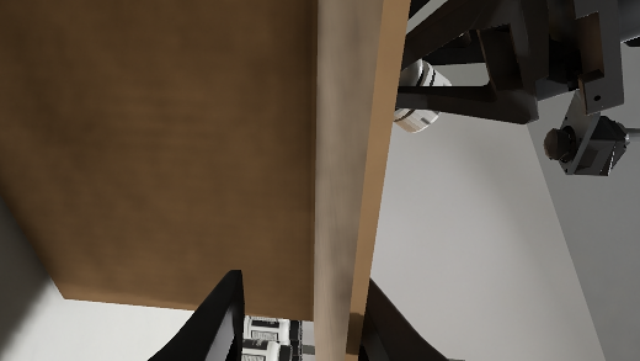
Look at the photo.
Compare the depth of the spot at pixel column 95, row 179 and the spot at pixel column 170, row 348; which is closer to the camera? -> spot at pixel column 170, row 348
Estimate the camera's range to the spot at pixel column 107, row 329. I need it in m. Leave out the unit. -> 0.320
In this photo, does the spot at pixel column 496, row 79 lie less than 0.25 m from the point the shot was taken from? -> yes
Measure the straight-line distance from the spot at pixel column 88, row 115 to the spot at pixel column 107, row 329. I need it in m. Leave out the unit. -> 0.210
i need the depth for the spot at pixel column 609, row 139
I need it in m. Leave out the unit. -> 0.237
